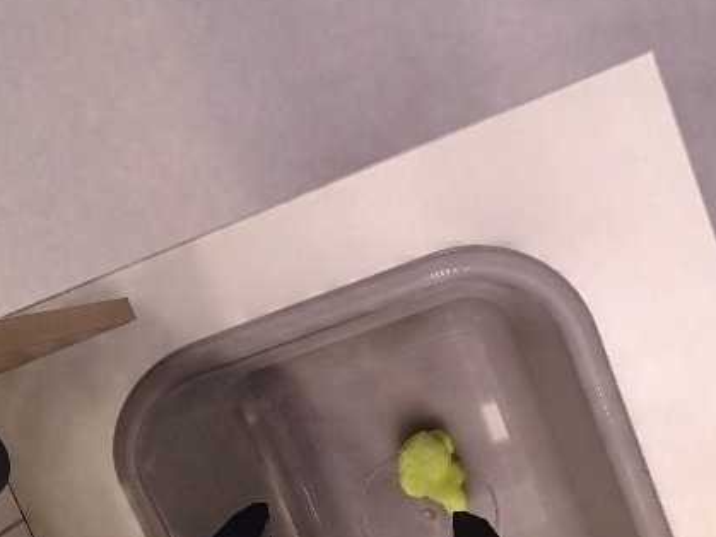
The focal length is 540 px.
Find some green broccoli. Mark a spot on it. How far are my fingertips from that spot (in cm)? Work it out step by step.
Where the fingertips would meet: at (362, 536), depth ≈ 16.5 cm
Green broccoli: at (416, 471), depth ≈ 23.3 cm
Forward = object depth - fingertip depth = 23.3 - 16.5 = 6.8 cm
Right of the fingertips ≈ 1.8 cm
Down from the fingertips ≈ 0.1 cm
Straight-line distance = √(forward² + right² + down²) = √(6.8² + 1.8² + 0.1²) = 7.0 cm
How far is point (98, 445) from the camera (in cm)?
20.6
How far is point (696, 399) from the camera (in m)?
0.186
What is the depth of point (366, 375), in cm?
25.5
